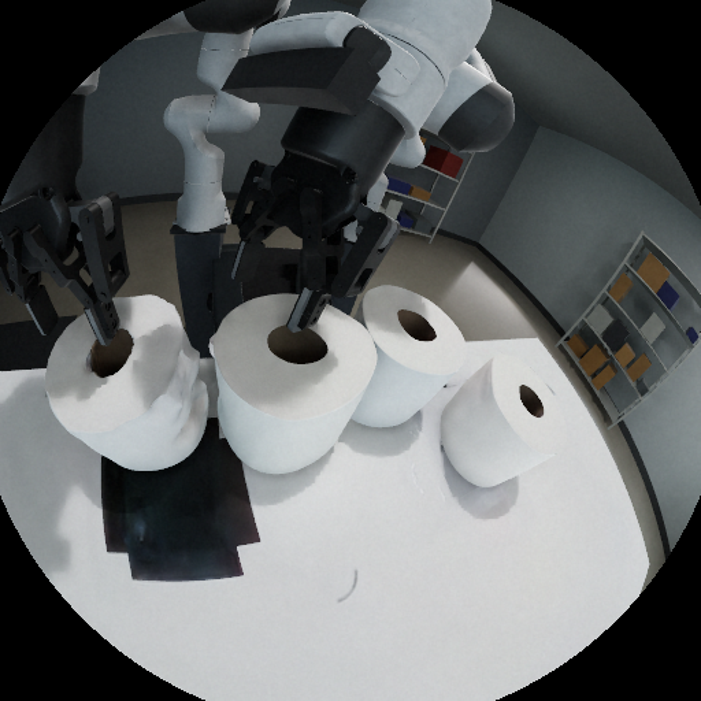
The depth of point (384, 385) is twenty-three centimetres.
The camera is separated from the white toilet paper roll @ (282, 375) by seventeen centimetres.
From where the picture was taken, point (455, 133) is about eighteen centimetres away.
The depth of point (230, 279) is sixty-five centimetres.
